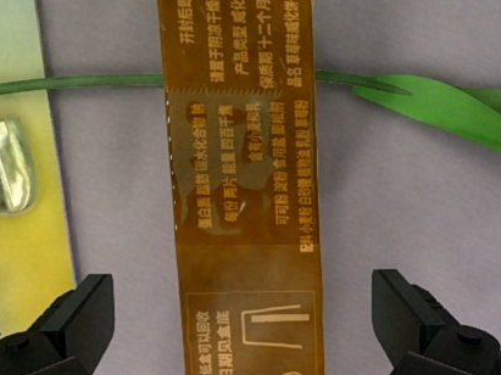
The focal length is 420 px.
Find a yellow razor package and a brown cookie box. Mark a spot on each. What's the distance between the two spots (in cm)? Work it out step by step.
Yellow razor package: pixel (0, 216), depth ≈ 18.1 cm
Brown cookie box: pixel (265, 252), depth ≈ 13.8 cm
Difference across the image ≈ 11.1 cm
Depth difference = 18.1 - 13.8 = 4.3 cm
Total distance = sqrt(difference across the image^2 + depth difference^2) = sqrt(11.1^2 + 4.3^2) = 11.9 cm
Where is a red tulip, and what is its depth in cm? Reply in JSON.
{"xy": [419, 102], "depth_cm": 18.0}
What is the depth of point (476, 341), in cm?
9.0
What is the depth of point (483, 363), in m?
0.084
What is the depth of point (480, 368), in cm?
8.3
